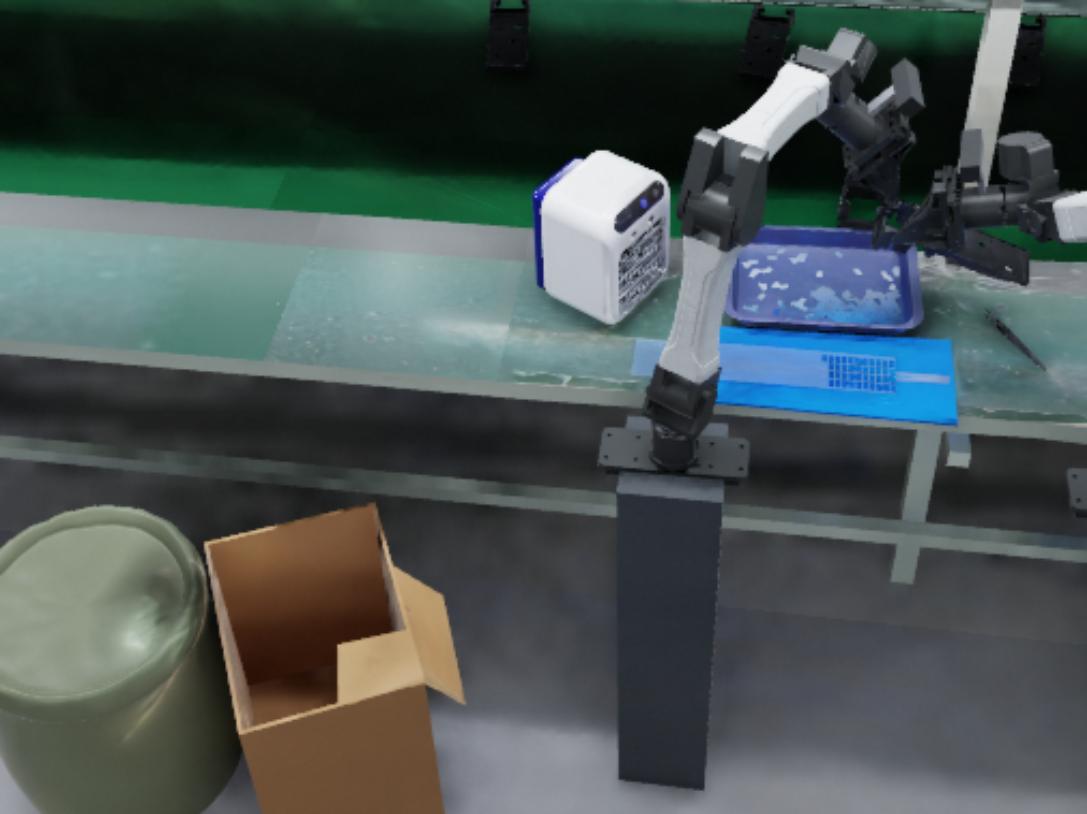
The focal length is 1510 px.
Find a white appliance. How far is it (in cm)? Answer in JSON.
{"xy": [613, 205], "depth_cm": 212.7}
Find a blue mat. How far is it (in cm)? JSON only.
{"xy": [879, 391], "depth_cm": 210.7}
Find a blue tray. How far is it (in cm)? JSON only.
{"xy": [838, 265], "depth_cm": 231.8}
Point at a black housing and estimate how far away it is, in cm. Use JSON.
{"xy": [497, 31], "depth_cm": 290.1}
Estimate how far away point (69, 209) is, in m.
2.536
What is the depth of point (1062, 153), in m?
2.546
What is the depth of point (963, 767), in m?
2.455
